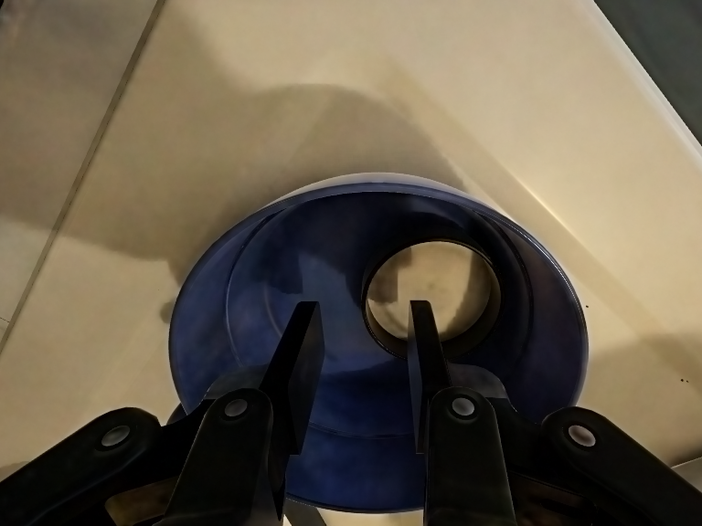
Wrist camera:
Determine the distance from the spot at (363, 32) to the spot at (259, 309).
Options: 4.6 centimeters | 9.9 centimeters
9.9 centimeters
Tell me if the spot at (430, 35) is beyond 20 centimeters from the camera.
Options: No | Yes
No
Taking 6 centimeters as the threshold, is the spot at (137, 312) beyond it from the camera?
Options: No | Yes
Yes
Judging from the image, how far is the spot at (326, 91) from the spot at (499, 480)?
Options: 21.3 centimeters | 5.3 centimeters | 10.6 centimeters
10.6 centimeters
The spot at (499, 480) closer than the spot at (363, 32)?
Options: Yes | No
Yes
Note to self: check how much farther the spot at (259, 309) is from the camera than the spot at (497, 47).
Options: 18.3 centimeters | 4.1 centimeters | 8.7 centimeters
4.1 centimeters
Could you estimate how far the spot at (326, 91) is from the camera?
Options: 23.5 centimeters | 15.7 centimeters | 10.5 centimeters
10.5 centimeters
The spot at (430, 35) is how far from the spot at (137, 312)?
Options: 14.5 centimeters | 29.4 centimeters
14.5 centimeters
